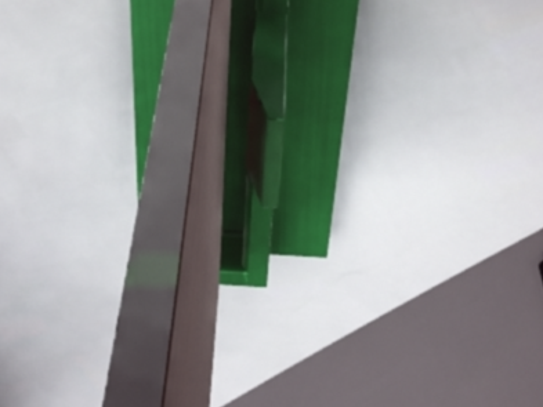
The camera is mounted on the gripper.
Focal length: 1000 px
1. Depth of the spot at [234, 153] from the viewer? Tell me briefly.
24 centimeters or so.
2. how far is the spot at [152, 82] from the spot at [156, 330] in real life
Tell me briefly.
Around 16 centimeters, point to point.
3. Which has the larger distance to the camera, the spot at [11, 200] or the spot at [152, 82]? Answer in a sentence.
The spot at [11, 200] lies farther out.
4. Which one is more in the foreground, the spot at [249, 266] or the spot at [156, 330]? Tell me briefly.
The spot at [156, 330], it seems.
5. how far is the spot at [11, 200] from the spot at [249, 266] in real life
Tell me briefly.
Roughly 7 centimeters.
